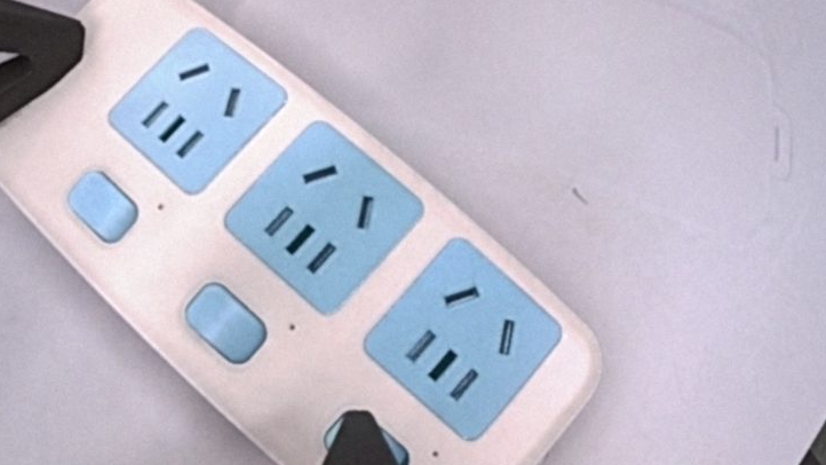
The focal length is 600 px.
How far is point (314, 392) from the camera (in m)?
0.129
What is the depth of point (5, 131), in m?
0.135
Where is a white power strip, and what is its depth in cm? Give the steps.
Pixel: (246, 259)
Edges: (186, 380), (388, 148)
Apparent size = √((388 − 186)² + (380 − 148)²) = 308 px
True size ≈ 6.9 cm
Depth = focal length × true size / apparent size = 600 × 6.9 / 308 = 13.4 cm
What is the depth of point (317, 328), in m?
0.130
